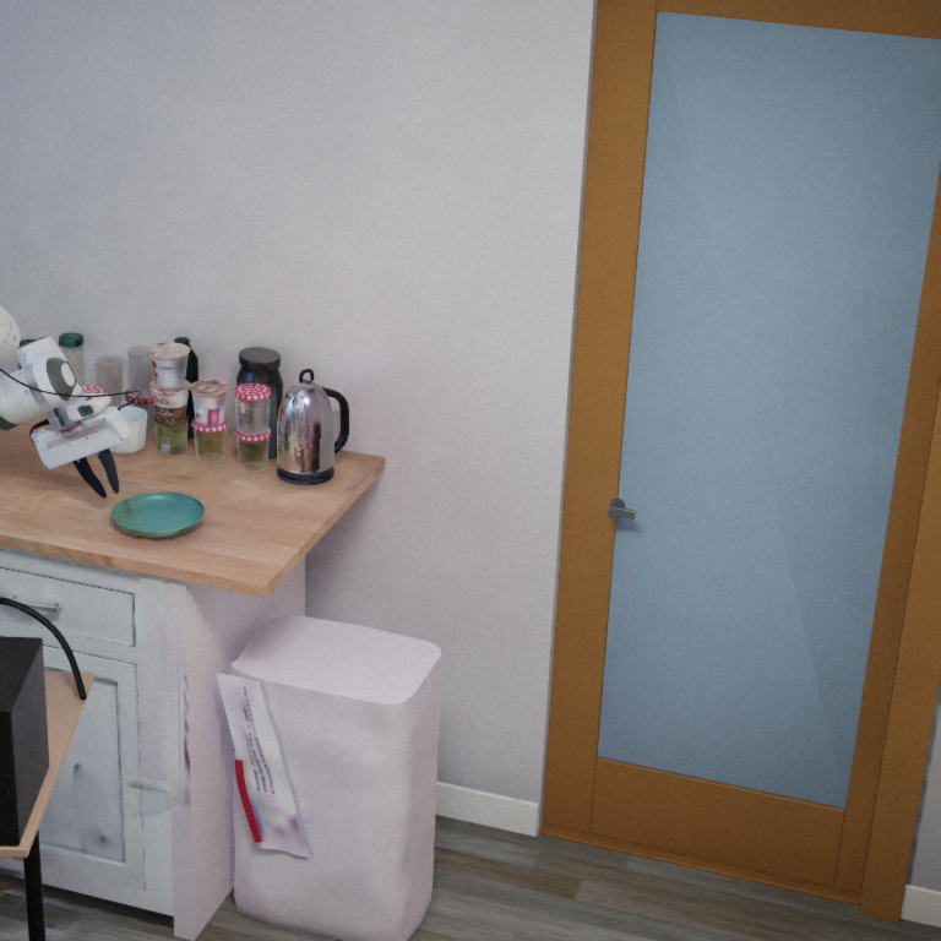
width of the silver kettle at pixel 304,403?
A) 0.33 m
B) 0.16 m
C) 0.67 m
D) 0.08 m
B
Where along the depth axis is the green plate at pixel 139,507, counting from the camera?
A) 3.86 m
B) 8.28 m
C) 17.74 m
A
